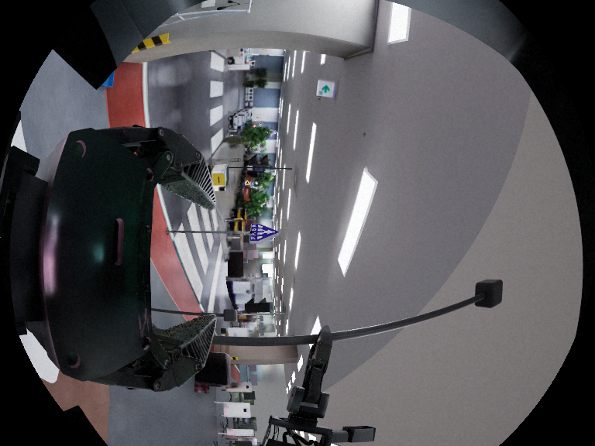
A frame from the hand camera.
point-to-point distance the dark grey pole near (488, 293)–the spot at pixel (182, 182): 74 cm
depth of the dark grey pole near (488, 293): 40 cm
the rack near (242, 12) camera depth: 95 cm
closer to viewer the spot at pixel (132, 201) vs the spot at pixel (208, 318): the spot at pixel (132, 201)
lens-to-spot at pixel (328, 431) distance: 20 cm
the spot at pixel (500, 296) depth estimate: 39 cm
